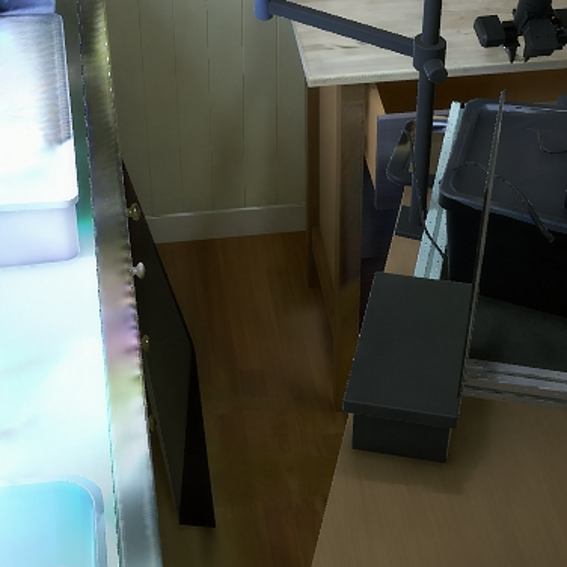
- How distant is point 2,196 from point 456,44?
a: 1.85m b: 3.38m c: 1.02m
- c: 1.02m
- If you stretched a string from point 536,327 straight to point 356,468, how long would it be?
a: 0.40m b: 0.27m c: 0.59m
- a: 0.40m
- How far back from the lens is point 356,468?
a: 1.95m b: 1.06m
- a: 1.95m
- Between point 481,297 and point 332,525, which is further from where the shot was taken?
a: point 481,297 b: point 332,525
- a: point 481,297
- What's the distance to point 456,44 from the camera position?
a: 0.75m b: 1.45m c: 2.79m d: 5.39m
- c: 2.79m
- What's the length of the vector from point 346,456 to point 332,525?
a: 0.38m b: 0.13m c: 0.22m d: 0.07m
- b: 0.13m
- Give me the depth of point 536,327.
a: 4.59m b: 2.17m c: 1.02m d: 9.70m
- b: 2.17m
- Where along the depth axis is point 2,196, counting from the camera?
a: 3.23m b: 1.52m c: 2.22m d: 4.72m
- c: 2.22m
